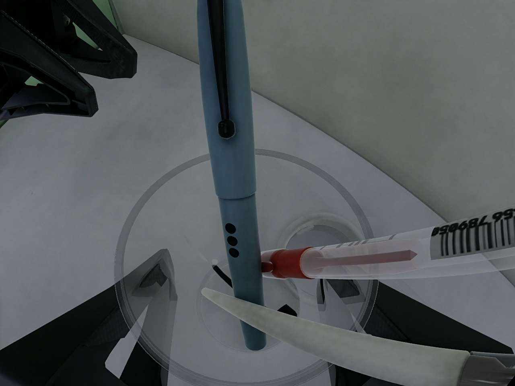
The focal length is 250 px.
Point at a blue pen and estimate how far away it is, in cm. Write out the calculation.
Location: (247, 276)
Edges: (226, 252), (260, 249)
Apparent size = √((260 - 226)² + (252 - 249)²) = 34 px
Physical size ≈ 1.2 cm
Depth = focal length · physical size / apparent size = 250 · 1.2 / 34 = 8.8 cm
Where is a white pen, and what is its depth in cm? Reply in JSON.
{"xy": [349, 354], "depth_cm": 3.4}
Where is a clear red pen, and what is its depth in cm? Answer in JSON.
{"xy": [461, 253], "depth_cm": 2.8}
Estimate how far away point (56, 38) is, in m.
0.081
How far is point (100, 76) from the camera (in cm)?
9.3
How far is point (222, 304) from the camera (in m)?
0.090
